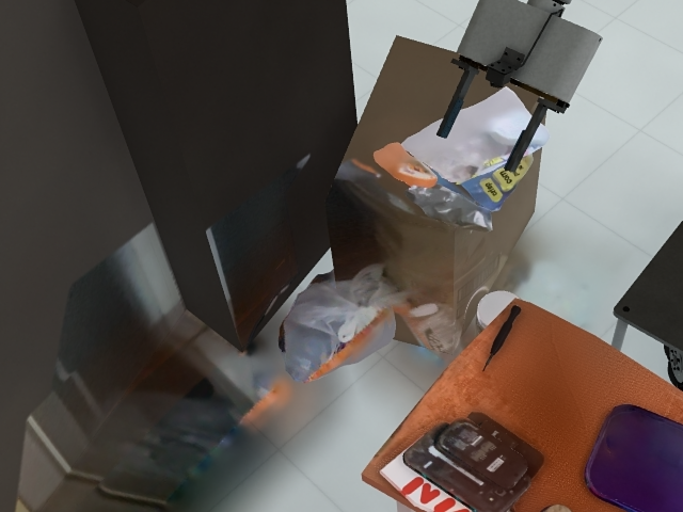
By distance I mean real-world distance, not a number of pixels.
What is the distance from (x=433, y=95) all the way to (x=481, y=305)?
1.382 feet

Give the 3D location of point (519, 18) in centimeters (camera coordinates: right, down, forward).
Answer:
(21.8, -29.1, 121.6)

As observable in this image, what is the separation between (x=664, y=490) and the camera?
125.1 cm

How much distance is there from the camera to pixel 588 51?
3.890 feet

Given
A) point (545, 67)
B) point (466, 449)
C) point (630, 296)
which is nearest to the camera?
point (545, 67)

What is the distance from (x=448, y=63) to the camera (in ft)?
6.49

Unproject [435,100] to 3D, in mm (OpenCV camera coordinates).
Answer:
(182, -300, 1917)

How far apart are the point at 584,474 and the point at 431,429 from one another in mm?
202

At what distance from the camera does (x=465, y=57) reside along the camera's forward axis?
50.07 inches

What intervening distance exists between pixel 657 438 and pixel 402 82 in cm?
92.7

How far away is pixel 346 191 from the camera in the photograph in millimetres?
1796

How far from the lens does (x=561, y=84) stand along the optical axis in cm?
119.3

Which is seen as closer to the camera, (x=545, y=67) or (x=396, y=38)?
(x=545, y=67)

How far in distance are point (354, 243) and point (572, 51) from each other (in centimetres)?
74.7

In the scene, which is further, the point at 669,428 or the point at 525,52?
the point at 669,428

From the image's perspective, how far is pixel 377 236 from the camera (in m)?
1.81

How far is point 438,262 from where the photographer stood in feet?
5.93
